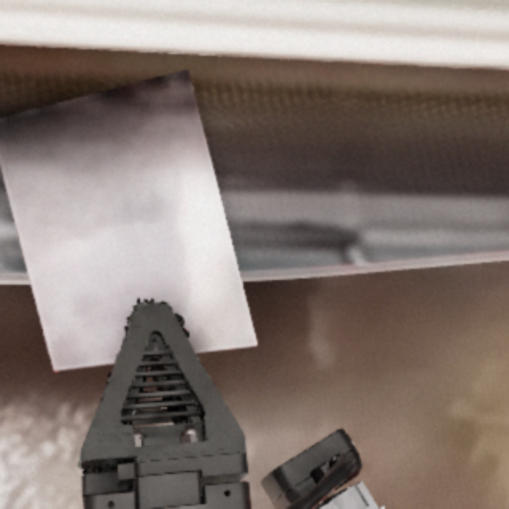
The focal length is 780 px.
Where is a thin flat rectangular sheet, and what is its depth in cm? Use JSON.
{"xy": [124, 182], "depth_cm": 38.8}
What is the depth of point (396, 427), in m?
0.795
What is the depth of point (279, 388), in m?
0.779
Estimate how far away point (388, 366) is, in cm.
80.7
